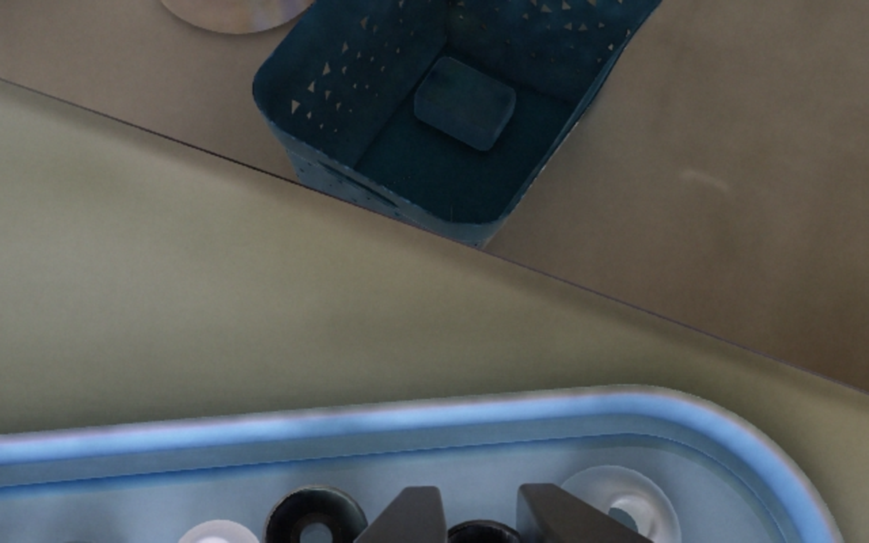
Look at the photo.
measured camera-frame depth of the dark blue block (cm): 102.4
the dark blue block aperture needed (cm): 10.4
